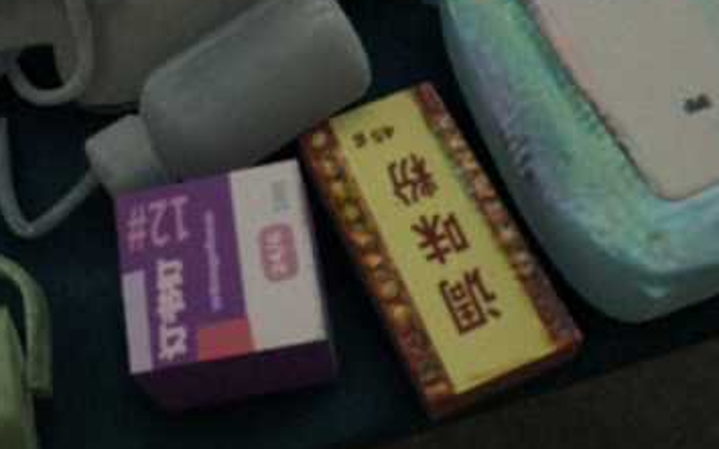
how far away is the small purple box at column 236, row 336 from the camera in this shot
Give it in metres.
0.275 metres

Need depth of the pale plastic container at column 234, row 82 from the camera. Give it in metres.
0.313 metres

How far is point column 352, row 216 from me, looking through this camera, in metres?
0.319 metres

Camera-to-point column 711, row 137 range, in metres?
0.279 metres

